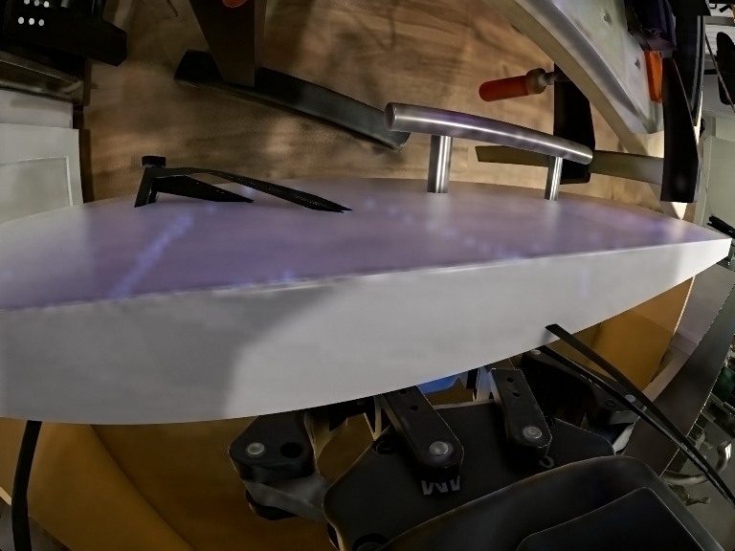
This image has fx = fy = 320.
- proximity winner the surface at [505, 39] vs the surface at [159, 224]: The surface at [159, 224].
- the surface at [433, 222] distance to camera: 0.07 m.
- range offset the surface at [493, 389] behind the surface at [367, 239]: 0.05 m.
